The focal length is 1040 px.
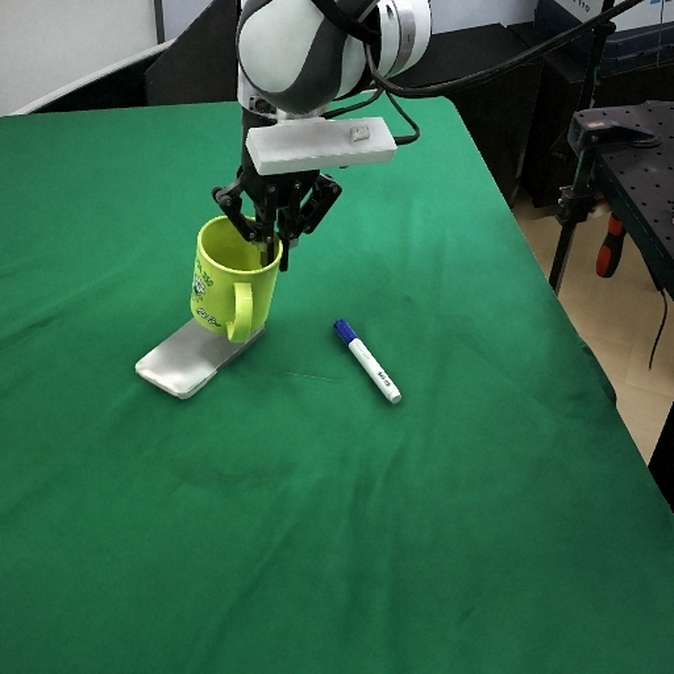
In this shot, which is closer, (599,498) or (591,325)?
(599,498)

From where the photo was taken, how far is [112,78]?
2.014 m

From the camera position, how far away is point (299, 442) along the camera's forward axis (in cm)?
106.0

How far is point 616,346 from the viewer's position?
2.273 meters

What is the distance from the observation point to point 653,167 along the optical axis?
119.1 cm

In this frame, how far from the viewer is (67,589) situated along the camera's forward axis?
0.923 meters

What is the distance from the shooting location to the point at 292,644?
89.3 cm

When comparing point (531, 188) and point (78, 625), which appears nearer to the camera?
point (78, 625)

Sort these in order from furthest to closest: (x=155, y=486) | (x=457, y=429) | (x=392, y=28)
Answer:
(x=457, y=429), (x=155, y=486), (x=392, y=28)

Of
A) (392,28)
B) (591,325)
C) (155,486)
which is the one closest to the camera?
(392,28)

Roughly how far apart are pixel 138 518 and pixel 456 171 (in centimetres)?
69.6

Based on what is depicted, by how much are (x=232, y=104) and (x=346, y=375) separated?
57.4 cm

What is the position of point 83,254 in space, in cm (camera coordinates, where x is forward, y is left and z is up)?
(126.0, 30.8, 10.0)

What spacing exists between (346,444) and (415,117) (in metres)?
0.647

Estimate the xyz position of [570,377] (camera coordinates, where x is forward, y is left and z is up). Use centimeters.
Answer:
(114.6, -25.8, -4.4)

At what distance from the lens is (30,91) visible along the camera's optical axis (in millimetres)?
2224

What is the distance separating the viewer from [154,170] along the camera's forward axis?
1.396 metres

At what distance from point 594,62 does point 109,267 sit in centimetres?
123.7

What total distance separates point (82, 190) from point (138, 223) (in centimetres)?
10.8

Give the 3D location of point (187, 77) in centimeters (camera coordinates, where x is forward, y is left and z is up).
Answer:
(203.0, 29.2, 50.8)

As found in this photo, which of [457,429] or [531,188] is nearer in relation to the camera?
[457,429]

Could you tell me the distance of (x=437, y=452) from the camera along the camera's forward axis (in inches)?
41.73

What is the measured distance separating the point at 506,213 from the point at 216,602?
0.682 m
